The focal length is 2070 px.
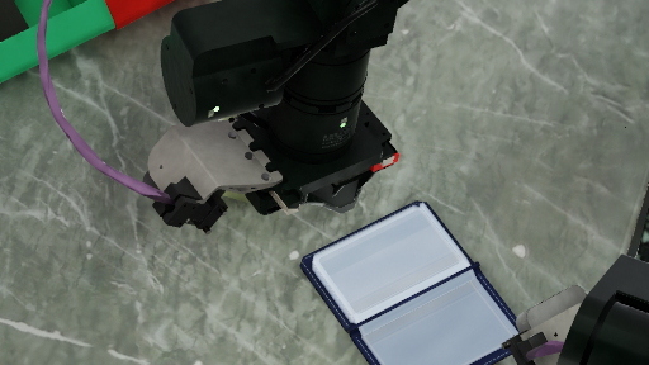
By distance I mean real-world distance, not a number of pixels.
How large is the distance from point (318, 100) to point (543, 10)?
0.378 m

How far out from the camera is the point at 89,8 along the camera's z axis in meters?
1.551

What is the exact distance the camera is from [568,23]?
160.0 cm

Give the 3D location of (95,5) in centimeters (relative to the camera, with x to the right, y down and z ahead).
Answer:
(-17.2, -13.3, 155.3)

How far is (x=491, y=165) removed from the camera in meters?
1.520

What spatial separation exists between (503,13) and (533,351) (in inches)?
17.97

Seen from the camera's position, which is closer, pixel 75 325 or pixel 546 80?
pixel 75 325

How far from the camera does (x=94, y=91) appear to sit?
1.562 metres

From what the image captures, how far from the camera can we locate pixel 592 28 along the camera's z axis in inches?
62.89

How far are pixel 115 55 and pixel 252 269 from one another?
0.225 metres

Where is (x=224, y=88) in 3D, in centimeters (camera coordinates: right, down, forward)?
(-5.9, -5.6, 123.5)

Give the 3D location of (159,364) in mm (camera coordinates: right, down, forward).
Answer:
(-113, 125, 1420)

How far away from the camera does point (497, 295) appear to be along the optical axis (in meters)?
1.448

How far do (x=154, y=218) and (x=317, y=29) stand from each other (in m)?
0.307

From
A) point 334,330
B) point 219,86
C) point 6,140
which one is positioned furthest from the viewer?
point 6,140

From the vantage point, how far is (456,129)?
1.539 meters

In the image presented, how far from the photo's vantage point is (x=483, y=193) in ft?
4.937

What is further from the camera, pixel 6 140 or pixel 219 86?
pixel 6 140

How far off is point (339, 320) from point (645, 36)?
352mm

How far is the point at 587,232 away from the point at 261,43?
36.0 cm

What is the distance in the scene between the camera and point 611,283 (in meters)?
1.004

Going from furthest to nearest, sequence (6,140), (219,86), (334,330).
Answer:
(6,140), (334,330), (219,86)
